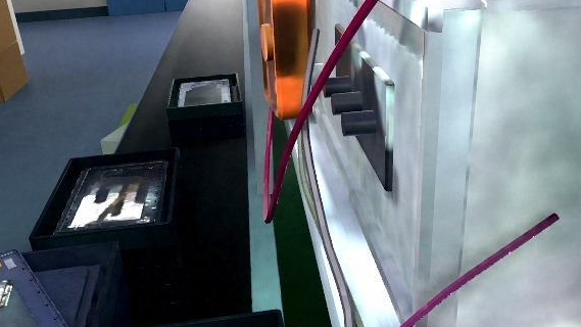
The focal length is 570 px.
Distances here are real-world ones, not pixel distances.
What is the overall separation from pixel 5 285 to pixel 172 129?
99.9 centimetres

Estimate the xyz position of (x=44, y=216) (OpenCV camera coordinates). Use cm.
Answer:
(-40.6, 8.7, 93.9)

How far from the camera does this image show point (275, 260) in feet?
3.711

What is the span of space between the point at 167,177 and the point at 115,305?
0.421 m

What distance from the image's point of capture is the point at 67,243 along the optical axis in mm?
882

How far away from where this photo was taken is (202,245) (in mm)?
1194

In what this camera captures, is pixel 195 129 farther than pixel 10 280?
Yes

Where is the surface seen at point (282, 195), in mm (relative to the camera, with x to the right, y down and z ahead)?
(-20, 77, 1375)

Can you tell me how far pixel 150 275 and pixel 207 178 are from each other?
0.576 meters

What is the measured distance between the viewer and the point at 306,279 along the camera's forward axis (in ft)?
3.507

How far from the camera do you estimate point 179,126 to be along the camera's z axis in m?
1.667

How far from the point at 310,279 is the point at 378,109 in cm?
78.7

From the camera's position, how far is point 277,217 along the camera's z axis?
1284 mm

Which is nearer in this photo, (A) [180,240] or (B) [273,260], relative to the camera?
(A) [180,240]

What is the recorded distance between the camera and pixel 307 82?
1.087ft

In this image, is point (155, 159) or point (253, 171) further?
point (253, 171)

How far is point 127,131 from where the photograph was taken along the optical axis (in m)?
1.830
